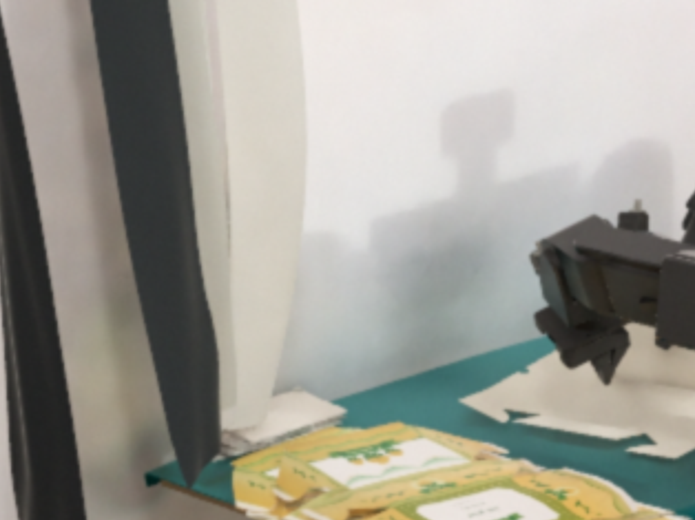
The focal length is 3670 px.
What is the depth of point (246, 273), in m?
3.606
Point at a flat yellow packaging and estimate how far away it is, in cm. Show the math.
Pixel: (392, 465)
Edges: (275, 485), (615, 485)
Size in the image = 615 - 275 = 340 px
Actual size ≈ 32.3 cm
Distance from the camera = focal length × actual size / size in the image = 3670 × 32.3 / 340 = 348.6 cm
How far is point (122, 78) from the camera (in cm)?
342.8
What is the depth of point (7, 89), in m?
3.310
